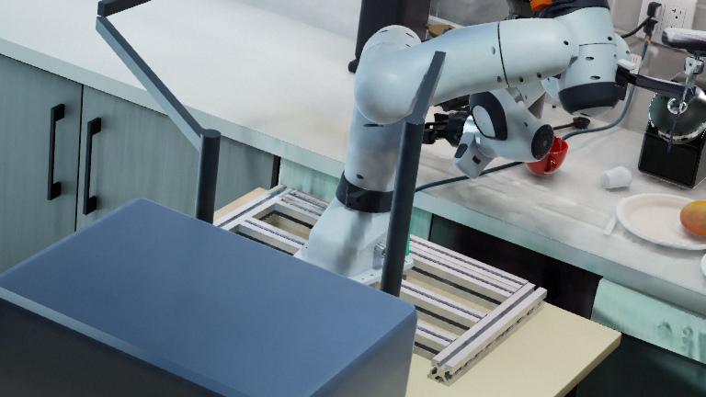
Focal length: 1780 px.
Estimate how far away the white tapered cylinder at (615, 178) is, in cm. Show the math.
True size: about 6.3 cm
Endpoints: (601, 183), (631, 173)
Size in pixels = sqrt((631 - 601)^2 + (183 - 173)^2) = 32 px
Depth = focal length * true size / size in pixels = 1780 * 6.3 / 32 = 350.4 cm
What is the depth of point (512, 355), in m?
2.92
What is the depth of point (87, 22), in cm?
404.1
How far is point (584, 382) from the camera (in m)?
3.41
